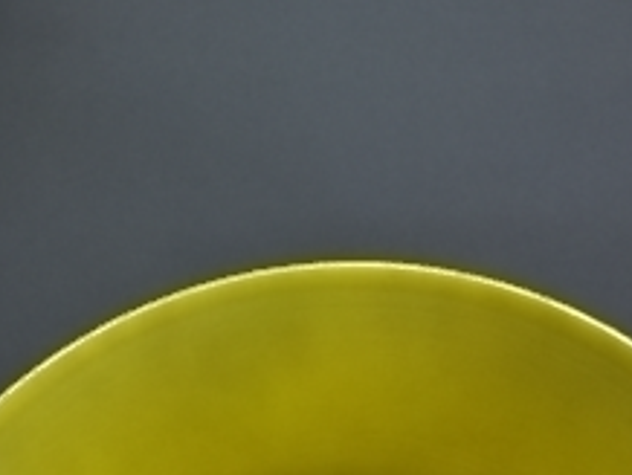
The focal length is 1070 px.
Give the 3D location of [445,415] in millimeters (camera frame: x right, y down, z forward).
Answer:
(30, 42, 247)

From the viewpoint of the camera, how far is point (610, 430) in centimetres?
22.5

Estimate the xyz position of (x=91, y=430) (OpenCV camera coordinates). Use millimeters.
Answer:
(-48, 41, 230)

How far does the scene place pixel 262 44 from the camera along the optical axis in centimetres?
39.4

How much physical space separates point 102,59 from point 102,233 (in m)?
0.084

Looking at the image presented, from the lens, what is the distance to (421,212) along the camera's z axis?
33.6 cm

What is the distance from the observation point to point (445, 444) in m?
0.250

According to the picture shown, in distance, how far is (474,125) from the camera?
1.187ft

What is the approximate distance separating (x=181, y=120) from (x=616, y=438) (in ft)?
0.655

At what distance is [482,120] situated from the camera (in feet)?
1.193

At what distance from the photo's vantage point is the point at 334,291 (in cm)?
23.8

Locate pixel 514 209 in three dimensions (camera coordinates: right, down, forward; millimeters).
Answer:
(63, -9, 335)

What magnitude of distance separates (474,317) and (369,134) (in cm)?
13.8

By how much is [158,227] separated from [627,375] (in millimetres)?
167

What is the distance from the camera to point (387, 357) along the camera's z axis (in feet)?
0.800

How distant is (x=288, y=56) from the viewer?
389 mm

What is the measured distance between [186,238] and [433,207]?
0.254 feet
